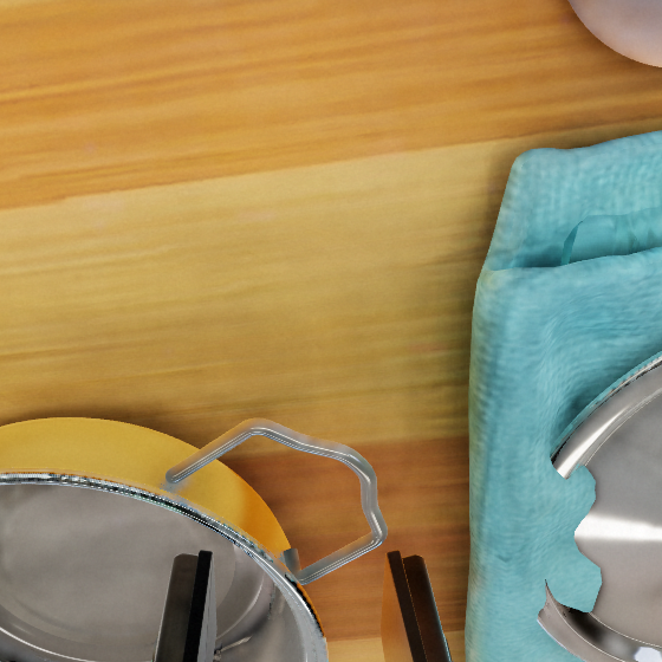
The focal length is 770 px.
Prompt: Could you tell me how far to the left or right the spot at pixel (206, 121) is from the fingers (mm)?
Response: Left 16 mm.

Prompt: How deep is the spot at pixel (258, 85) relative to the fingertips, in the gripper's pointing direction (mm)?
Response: Approx. 10 mm.

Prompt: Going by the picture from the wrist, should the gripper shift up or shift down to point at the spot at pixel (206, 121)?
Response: Up.

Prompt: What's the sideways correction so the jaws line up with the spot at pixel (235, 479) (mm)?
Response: Left 12 mm.

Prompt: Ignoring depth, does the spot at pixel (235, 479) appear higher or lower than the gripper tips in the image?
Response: Higher.

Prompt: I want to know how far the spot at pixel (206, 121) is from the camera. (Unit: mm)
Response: Approx. 125 mm.

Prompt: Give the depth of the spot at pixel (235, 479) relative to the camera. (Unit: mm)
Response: Approx. 149 mm.

